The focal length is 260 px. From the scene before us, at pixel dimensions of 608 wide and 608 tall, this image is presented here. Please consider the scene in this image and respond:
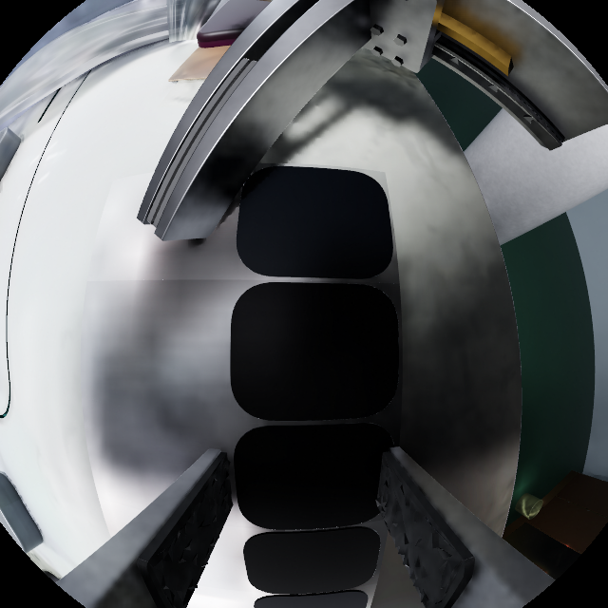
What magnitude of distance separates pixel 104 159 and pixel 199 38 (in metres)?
0.101

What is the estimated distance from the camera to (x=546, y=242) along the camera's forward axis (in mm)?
985

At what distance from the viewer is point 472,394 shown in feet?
0.259

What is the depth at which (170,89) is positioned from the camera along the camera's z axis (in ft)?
0.301

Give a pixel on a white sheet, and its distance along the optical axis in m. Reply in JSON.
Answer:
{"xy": [176, 346], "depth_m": 0.073}

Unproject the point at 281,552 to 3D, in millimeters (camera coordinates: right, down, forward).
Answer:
(-8, 90, 62)

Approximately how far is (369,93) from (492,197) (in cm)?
25.9

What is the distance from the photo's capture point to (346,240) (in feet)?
0.264

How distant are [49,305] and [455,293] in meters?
0.165

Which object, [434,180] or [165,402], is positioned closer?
[165,402]

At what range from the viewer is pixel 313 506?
6.7 cm

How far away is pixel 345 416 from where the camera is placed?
7.2 cm

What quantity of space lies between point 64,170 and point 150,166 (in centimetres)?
6.5

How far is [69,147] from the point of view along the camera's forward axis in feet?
0.273

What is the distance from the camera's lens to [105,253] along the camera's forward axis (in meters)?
0.075

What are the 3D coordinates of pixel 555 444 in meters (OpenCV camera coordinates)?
(1.454, 0.811, 0.814)
